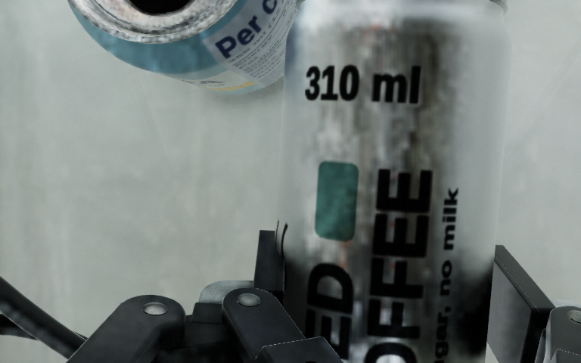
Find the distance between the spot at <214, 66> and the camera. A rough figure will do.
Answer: 7 inches
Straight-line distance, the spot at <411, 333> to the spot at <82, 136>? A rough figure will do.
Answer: 8 inches
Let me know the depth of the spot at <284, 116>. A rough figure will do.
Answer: 6 inches
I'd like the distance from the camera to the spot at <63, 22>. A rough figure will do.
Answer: 11 inches
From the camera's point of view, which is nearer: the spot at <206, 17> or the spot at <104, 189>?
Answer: The spot at <206, 17>
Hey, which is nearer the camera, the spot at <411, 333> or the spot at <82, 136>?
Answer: The spot at <411, 333>
